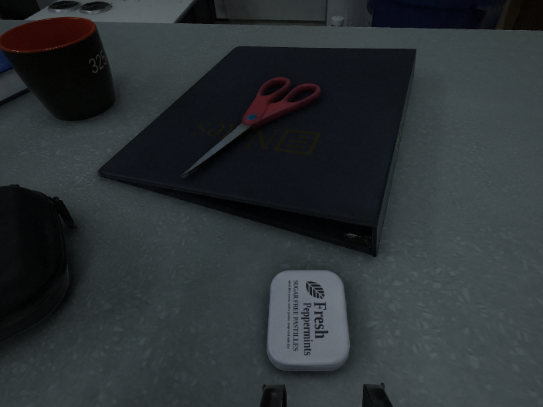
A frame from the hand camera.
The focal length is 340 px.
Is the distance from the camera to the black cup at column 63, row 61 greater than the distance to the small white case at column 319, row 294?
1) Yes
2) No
1
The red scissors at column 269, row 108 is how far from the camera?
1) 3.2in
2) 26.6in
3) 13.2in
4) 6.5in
3
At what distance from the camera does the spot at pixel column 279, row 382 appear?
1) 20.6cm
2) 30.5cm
1
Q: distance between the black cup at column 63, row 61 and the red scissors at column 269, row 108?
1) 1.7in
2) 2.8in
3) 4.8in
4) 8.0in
4
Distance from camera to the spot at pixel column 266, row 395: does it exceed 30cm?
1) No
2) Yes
1
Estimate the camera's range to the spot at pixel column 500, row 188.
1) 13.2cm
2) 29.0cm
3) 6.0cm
2
